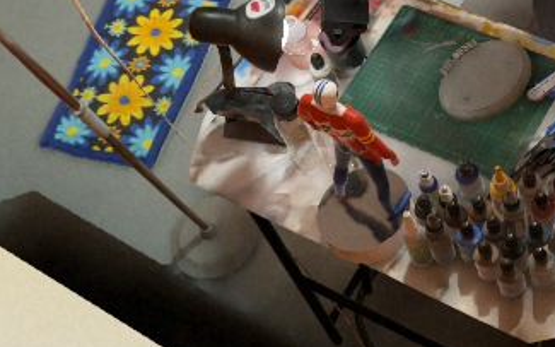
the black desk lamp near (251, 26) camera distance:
161 centimetres
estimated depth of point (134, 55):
290 centimetres
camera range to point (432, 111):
177 centimetres
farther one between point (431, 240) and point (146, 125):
Point (146, 125)
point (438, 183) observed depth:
166 centimetres
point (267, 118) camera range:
180 centimetres
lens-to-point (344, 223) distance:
167 centimetres
